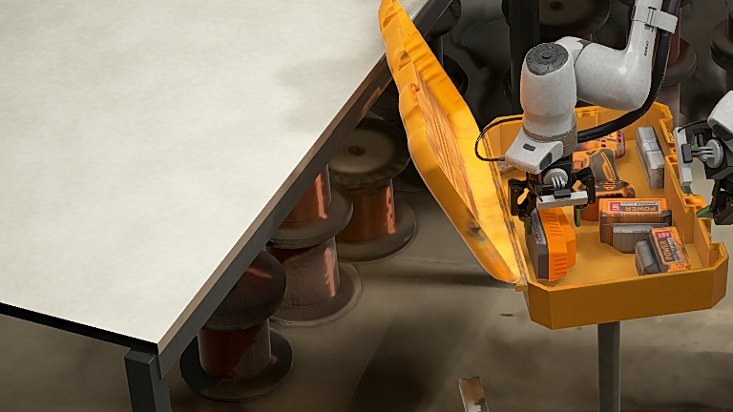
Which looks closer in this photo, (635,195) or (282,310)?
(635,195)

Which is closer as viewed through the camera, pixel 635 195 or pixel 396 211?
pixel 635 195

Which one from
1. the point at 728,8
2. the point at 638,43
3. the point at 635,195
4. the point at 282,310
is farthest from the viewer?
the point at 282,310

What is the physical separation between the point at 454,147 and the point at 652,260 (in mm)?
417

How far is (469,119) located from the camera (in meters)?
4.36

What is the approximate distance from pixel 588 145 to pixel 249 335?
3.437ft

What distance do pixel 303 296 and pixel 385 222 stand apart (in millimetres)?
300

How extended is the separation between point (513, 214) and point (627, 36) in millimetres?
1621

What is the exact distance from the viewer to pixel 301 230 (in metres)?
5.21

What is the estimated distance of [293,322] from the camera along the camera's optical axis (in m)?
5.33

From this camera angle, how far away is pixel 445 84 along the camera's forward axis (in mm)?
4328

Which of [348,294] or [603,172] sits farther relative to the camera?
[348,294]

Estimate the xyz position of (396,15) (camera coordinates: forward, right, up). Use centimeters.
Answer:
(415.0, 5.0, 31.9)

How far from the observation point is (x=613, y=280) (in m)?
4.01

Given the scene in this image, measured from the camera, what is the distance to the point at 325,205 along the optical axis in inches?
206.68

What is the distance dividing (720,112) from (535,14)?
1551 millimetres

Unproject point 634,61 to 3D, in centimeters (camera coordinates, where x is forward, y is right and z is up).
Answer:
(396.2, 42.8, 23.1)

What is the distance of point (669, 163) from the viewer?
425.8cm

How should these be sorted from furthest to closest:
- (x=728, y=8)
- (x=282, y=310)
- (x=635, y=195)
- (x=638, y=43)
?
(x=282, y=310)
(x=728, y=8)
(x=635, y=195)
(x=638, y=43)

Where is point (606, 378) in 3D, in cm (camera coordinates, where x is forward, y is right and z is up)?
(439.7, 42.6, -30.6)

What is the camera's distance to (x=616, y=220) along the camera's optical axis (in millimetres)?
4174

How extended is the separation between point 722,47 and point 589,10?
38.8cm

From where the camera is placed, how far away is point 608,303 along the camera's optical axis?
4.04m
